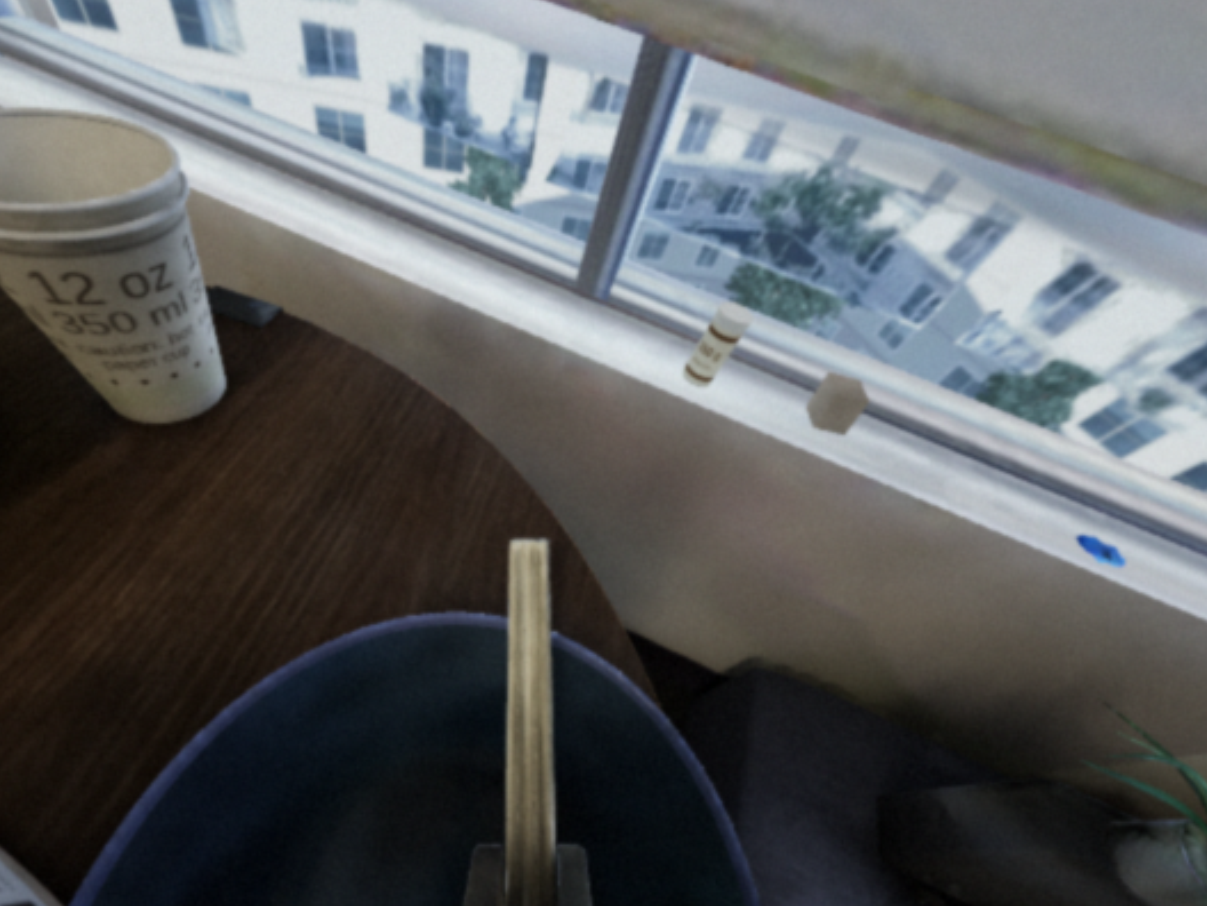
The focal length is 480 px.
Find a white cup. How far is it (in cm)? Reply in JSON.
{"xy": [104, 202], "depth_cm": 17.6}
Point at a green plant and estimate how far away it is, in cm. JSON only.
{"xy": [1155, 868], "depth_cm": 52.5}
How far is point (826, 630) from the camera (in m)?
0.944
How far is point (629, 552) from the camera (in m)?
1.009
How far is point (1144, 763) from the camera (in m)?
0.868
